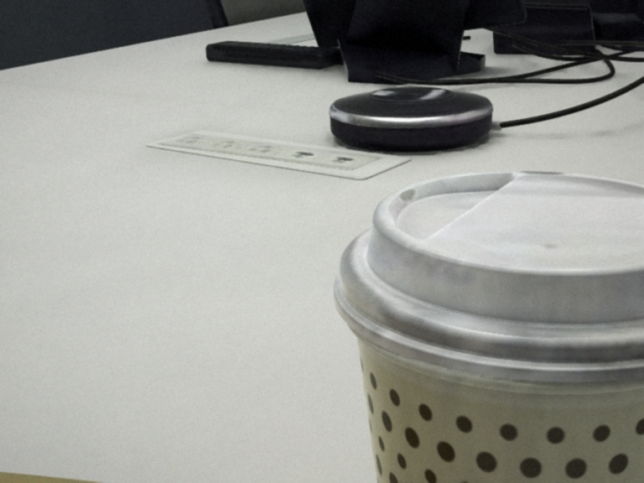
Input: I'd like to know which is nearer the camera: the spot at pixel x=620, y=35 or the black conference speaker puck at x=428, y=126.
A. the spot at pixel x=620, y=35 B. the black conference speaker puck at x=428, y=126
Output: B. the black conference speaker puck at x=428, y=126
Input: What's the 3D distance the long black bar at x=278, y=52 to the black conference speaker puck at x=428, y=126?
A. 48.4cm B. 29.8cm C. 18.4cm
Output: A. 48.4cm
Input: How far is the spot at pixel x=144, y=354 from me, looking through this camera?
A. 49.1cm B. 89.2cm C. 162.1cm D. 294.6cm
Output: A. 49.1cm
Input: i need the depth for the long black bar at x=278, y=52
A. 239.6cm B. 842.1cm C. 127.8cm D. 449.2cm
Output: C. 127.8cm
Input: Camera distance of the spot at pixel x=518, y=242?
A. 21.2cm B. 11.8cm C. 6.6cm D. 3.7cm
Output: A. 21.2cm
Input: Nearer to camera: the spot at pixel x=589, y=92, or the spot at pixel x=573, y=17?
A. the spot at pixel x=573, y=17 B. the spot at pixel x=589, y=92
Output: B. the spot at pixel x=589, y=92
Input: Please report the distance between the lens and the spot at pixel x=36, y=449.
A. 40.9cm B. 61.8cm
Output: A. 40.9cm
